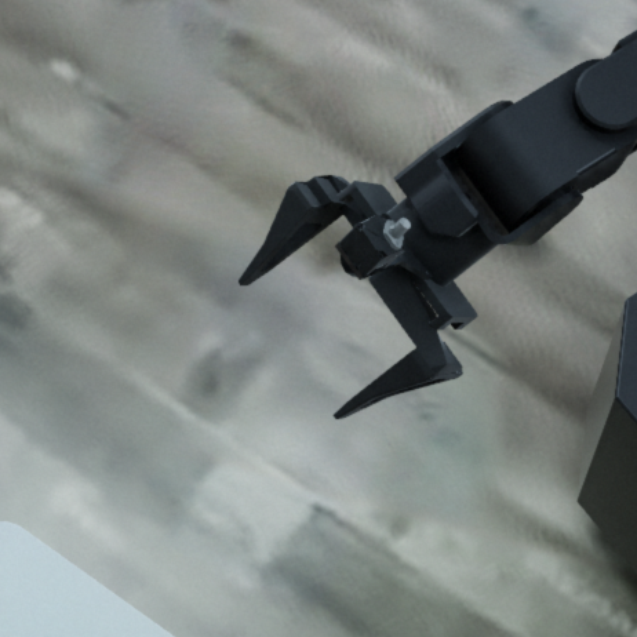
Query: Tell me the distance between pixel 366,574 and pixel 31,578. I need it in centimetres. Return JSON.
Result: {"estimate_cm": 86}
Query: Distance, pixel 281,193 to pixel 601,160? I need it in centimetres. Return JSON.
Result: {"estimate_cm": 89}
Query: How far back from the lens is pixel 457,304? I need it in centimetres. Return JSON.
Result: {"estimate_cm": 165}
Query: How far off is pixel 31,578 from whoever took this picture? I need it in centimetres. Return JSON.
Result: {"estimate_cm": 150}
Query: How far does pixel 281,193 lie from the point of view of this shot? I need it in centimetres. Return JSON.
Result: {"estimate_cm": 249}
